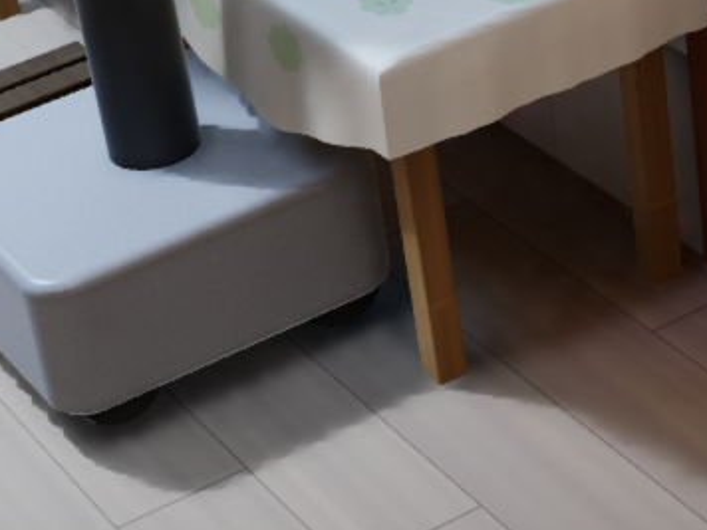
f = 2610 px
(1) How much distance separates the camera from the surface at <163, 52>?
Solution: The surface at <163, 52> sits about 3.44 metres away.
(2) From where this photo was taken, how far away is the surface at <604, 380>?
Solution: 3.42 metres.
(3) Let me know the depth of the surface at <92, 415>.
Solution: I'd say 3.42 metres.
(4) depth from camera for the surface at <388, 413>
Solution: Its depth is about 3.42 metres.
(5) Quick one: depth of the surface at <551, 272>?
Solution: About 3.65 metres from the camera.
